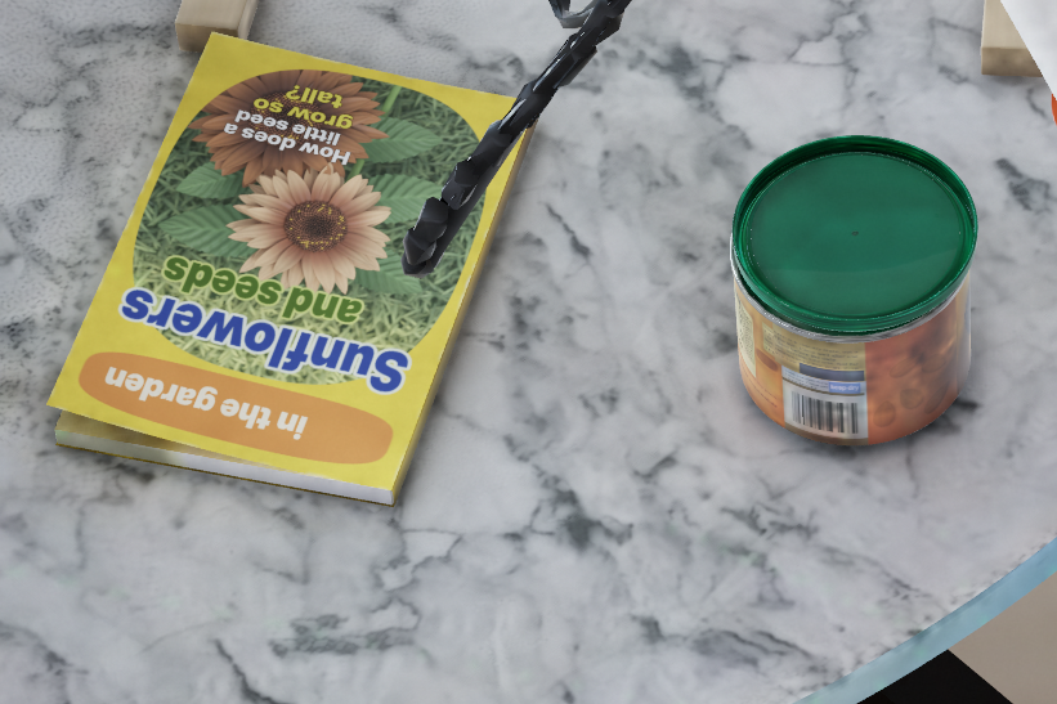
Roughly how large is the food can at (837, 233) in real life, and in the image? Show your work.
Real span ≈ 8.7 cm
Edges: (731, 233), (978, 233)
Apparent span = 978 - 731 = 247 px
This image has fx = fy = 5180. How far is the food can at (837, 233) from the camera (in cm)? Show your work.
Distance from the camera = focal length · real span / apparent span = 5180 · 8.7 / 247 = 182.5 cm
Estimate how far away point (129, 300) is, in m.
1.881
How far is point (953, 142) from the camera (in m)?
1.935
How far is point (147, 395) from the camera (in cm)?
185.5
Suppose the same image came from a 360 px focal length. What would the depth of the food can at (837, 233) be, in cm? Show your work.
Distance from the camera = focal length · real span / apparent span = 360 · 8.7 / 247 = 12.7 cm
